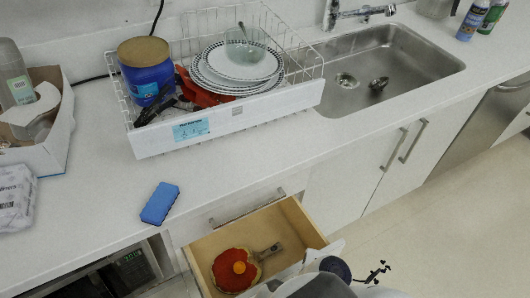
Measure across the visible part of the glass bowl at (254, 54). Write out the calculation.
Physical span ≈ 13.8 cm
Opposite edges: (223, 46), (268, 46)
Apparent span = 268 - 223 = 45 px
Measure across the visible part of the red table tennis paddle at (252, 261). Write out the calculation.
Physical span ≈ 25.6 cm
Opposite edges: (212, 282), (282, 246)
Apparent span = √((282 - 212)² + (282 - 246)²) = 79 px
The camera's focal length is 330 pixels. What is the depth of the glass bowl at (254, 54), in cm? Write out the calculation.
Depth = focal length · physical span / apparent span = 330 · 13.8 / 45 = 101.2 cm
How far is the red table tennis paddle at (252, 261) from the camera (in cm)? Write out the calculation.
Depth = focal length · physical span / apparent span = 330 · 25.6 / 79 = 106.9 cm
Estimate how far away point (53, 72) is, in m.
0.963
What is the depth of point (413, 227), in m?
1.785
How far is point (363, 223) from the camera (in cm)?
178.1
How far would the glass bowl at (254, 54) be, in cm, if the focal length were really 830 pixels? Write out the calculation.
Depth = focal length · physical span / apparent span = 830 · 13.8 / 45 = 254.5 cm
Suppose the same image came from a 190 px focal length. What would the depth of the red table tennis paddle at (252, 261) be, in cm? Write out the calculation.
Depth = focal length · physical span / apparent span = 190 · 25.6 / 79 = 61.6 cm
